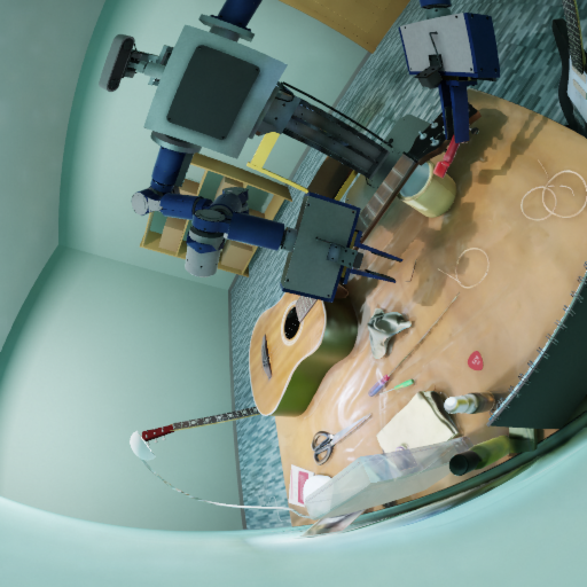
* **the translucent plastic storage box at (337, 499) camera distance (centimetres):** 24.2
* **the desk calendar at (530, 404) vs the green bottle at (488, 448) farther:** green bottle
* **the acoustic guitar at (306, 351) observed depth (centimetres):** 61.3
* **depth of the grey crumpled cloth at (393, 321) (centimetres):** 51.2
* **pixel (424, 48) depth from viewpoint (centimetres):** 27.5
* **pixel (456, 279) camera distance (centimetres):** 42.8
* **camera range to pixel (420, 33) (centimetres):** 26.3
